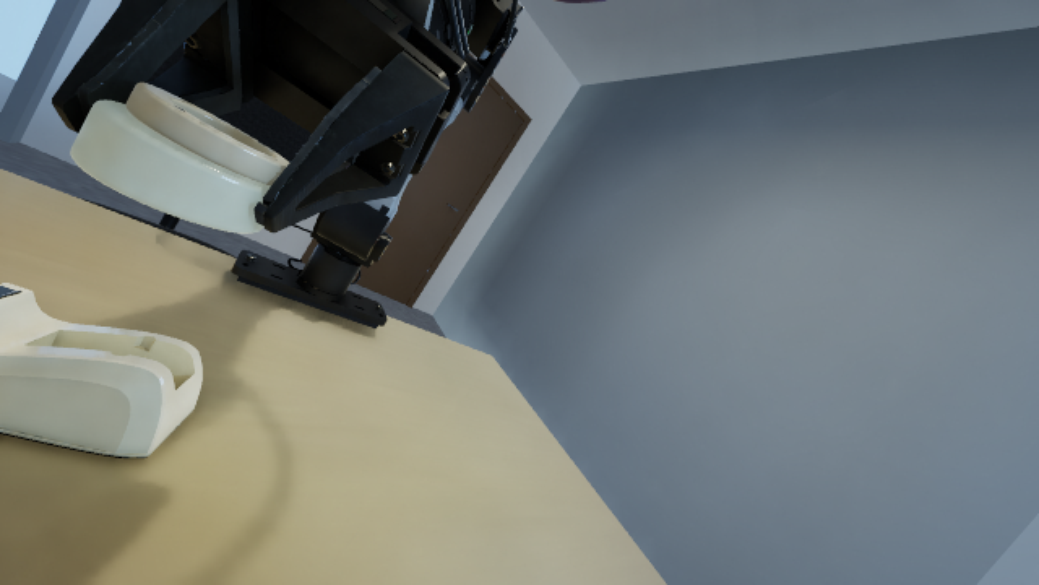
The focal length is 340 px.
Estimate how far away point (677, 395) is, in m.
1.55
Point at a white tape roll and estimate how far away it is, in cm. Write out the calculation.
Pixel: (223, 192)
Endpoints: (154, 209), (187, 149)
Size in pixels = √((187 - 154)² + (209 - 149)²) = 68 px
Physical size ≈ 1.8 cm
Depth = focal length · physical size / size in pixels = 340 · 1.8 / 68 = 9.0 cm
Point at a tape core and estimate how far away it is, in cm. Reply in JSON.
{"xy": [232, 156], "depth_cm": 9.5}
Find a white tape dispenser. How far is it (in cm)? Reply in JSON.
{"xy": [57, 374], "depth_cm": 18.1}
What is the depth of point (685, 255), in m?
1.80
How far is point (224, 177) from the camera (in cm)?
9.5
